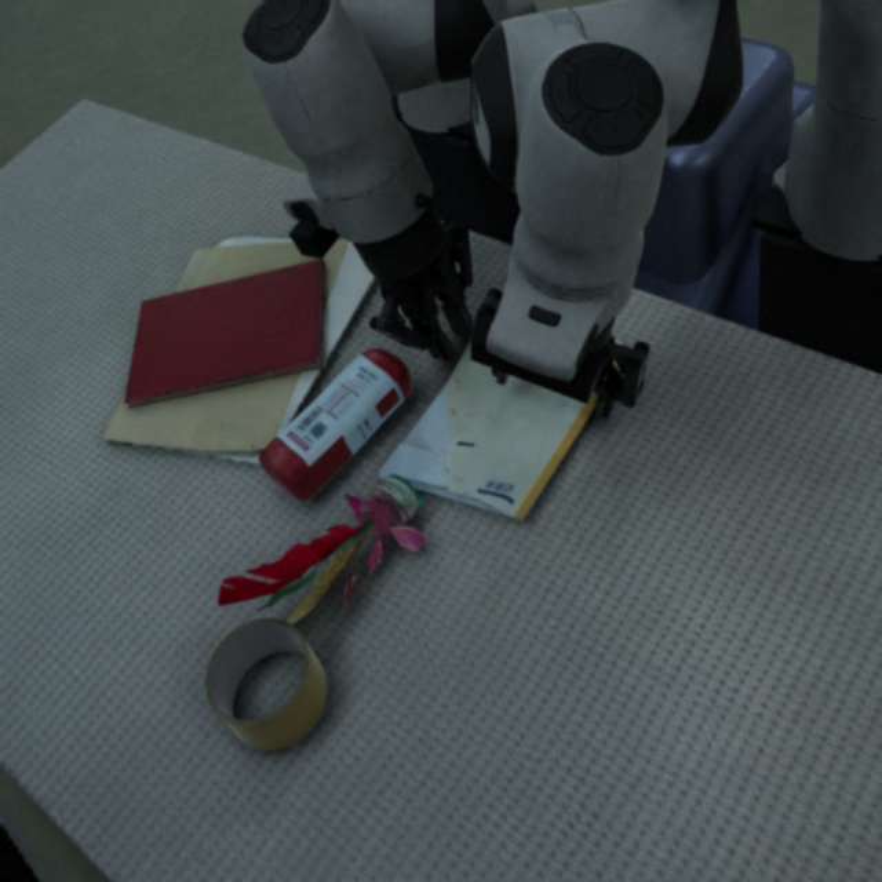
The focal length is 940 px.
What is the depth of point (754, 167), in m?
1.009
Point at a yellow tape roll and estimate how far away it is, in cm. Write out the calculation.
Pixel: (247, 637)
Opposite edges: (231, 632), (301, 737)
Span in the image = √((301 − 231)² + (737 − 632)²) = 126 px
Physical span ≈ 9.7 cm
Distance = focal length × physical span ÷ span in the image = 940 × 9.7 ÷ 126 = 72.4 cm
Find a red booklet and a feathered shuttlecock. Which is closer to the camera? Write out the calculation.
Red booklet: pixel (222, 331), depth ≈ 97.2 cm
Feathered shuttlecock: pixel (387, 499), depth ≈ 77.7 cm
Comparison: 77.7 < 97.2
Answer: feathered shuttlecock
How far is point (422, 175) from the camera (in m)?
0.742
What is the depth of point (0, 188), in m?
1.280
